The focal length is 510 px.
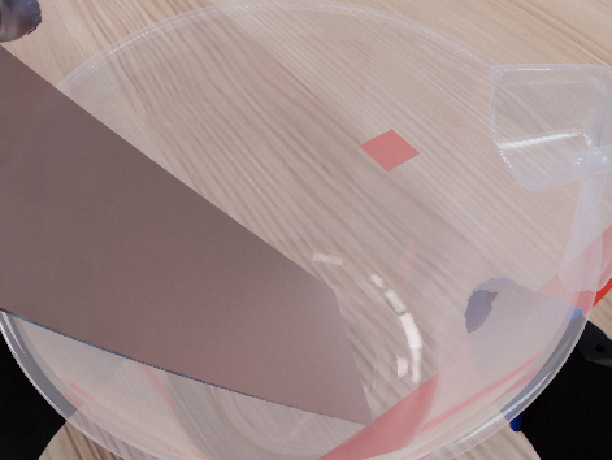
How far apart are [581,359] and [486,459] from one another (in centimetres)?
8.8

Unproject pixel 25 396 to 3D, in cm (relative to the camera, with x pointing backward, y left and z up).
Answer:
(-8.8, 5.6, -3.3)

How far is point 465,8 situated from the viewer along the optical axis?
0.310 metres

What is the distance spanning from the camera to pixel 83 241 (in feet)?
0.229

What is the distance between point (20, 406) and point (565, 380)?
4.09 inches

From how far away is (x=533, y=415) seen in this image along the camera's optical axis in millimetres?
93

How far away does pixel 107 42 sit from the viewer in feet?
0.963

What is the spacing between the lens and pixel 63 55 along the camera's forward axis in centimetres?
28.9

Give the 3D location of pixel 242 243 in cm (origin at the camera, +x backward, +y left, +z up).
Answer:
(-11.5, 1.4, -0.3)

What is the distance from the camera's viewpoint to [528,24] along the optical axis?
30.2 cm

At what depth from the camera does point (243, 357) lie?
0.092 metres

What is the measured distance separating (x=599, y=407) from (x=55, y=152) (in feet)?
0.317

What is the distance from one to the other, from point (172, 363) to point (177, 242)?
0.025 m

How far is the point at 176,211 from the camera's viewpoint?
9.7cm

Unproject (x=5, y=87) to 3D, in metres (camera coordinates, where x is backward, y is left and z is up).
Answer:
(-0.067, 0.046, 0.021)

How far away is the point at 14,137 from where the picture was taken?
0.065 meters
